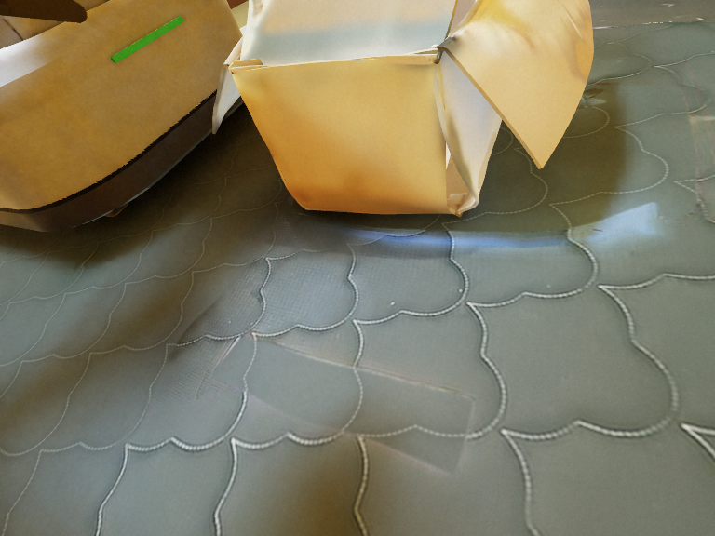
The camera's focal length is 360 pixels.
**Next, the distance between the point at (353, 127) and the point at (77, 216). Answer in mm.**
487 mm

**I want to know how far the point at (357, 78) is from the camera. Answer in mm.**
312 mm

**What's the z-distance of the point at (77, 216) from the camera in mm?**
559 mm

**So is the point at (554, 37) further from the camera than 730 mm, would you say?**
no

